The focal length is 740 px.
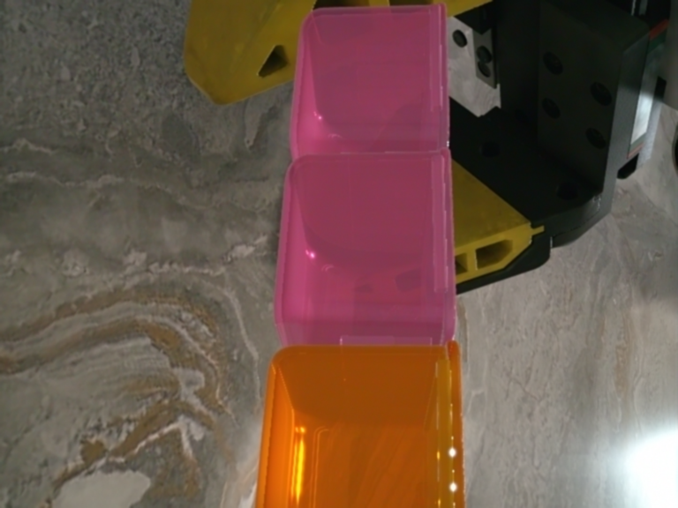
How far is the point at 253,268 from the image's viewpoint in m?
0.201

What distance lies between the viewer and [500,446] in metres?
0.255

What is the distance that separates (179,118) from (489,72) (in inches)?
3.82

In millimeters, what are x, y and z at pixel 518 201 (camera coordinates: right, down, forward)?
(49, -14, 200)

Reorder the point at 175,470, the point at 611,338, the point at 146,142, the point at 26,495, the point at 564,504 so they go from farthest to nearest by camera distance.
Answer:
1. the point at 611,338
2. the point at 564,504
3. the point at 146,142
4. the point at 175,470
5. the point at 26,495

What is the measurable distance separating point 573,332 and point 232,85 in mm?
235

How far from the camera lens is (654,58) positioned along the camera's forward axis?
168 mm

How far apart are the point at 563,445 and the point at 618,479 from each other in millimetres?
42

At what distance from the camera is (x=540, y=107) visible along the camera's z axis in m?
0.196

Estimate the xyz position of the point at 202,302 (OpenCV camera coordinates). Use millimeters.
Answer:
(-34, 12, 185)

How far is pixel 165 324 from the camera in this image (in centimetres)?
17.5

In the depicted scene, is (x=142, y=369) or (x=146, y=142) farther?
(x=146, y=142)

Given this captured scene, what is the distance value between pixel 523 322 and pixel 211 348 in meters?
0.154

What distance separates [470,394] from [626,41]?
0.444 ft

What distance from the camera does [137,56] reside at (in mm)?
196

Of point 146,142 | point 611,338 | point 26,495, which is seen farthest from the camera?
point 611,338

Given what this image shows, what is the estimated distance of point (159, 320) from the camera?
17.4 centimetres

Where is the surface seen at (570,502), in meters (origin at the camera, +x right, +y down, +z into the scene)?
(0.087, 0.093, 0.276)

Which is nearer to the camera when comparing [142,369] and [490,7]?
[142,369]

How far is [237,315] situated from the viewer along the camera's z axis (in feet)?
0.629

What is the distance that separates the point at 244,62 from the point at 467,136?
103 millimetres

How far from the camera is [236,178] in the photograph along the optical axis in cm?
20.7

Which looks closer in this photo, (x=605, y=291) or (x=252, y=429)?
(x=252, y=429)
